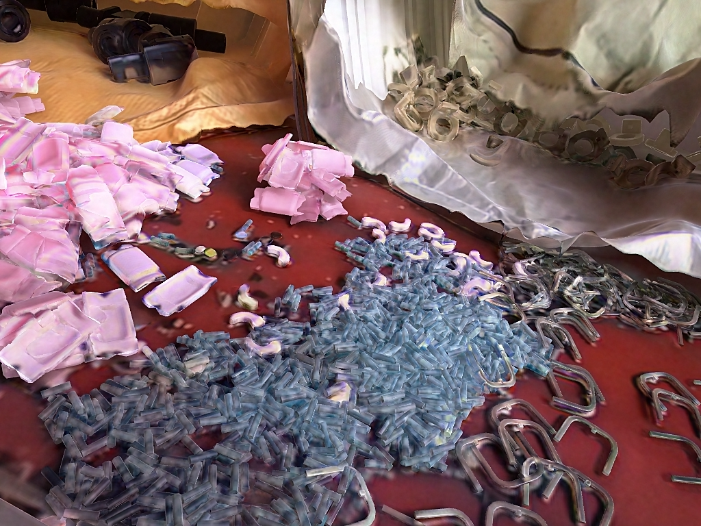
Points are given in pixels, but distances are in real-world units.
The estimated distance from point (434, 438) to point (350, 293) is 0.067 metres.
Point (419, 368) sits 0.170 metres from the camera.
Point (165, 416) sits 0.148 metres from the camera.
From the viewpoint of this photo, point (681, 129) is 0.294 metres away.
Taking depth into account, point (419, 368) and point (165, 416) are 0.079 metres apart.
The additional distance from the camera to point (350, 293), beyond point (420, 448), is 0.048 metres.
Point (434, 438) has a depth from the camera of 0.156 metres.
